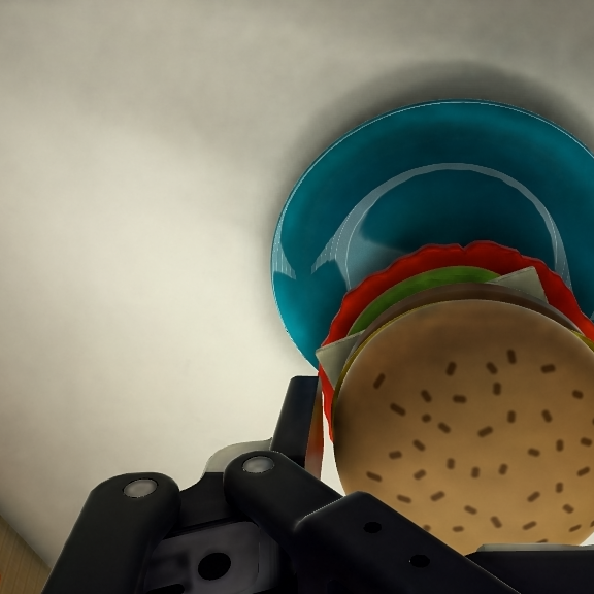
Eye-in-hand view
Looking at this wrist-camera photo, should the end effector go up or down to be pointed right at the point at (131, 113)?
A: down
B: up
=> B
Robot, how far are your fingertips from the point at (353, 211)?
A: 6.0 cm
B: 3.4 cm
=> A
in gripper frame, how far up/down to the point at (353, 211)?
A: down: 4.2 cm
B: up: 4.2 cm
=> B
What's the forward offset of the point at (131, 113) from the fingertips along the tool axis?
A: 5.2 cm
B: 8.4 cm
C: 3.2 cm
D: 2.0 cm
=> D
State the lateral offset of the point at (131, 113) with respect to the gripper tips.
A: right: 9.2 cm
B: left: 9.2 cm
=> B
